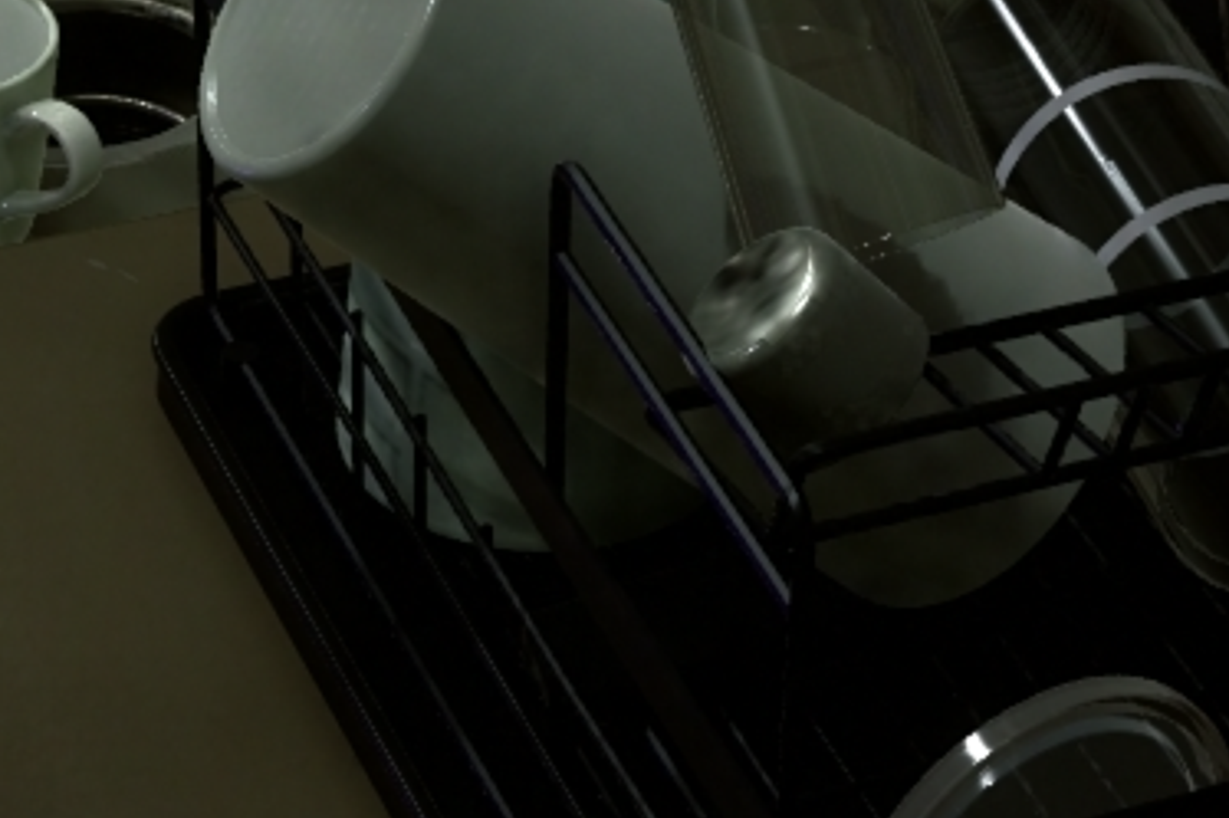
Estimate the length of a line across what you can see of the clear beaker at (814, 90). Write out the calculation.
Physical size ≈ 4.6 cm
Edges: (706, 130), (943, 44)
Size in the image = √((943 − 706)² + (130 − 44)²) = 252 px
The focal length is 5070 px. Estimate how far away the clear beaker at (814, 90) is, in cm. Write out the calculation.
Depth = focal length × physical size ÷ size in the image = 5070 × 4.6 ÷ 252 = 92.5 cm
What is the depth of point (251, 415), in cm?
117.5
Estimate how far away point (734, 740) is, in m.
1.090
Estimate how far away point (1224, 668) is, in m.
1.117
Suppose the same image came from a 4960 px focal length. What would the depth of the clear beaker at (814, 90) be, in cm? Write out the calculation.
Depth = focal length × physical size ÷ size in the image = 4960 × 4.6 ÷ 252 = 90.5 cm
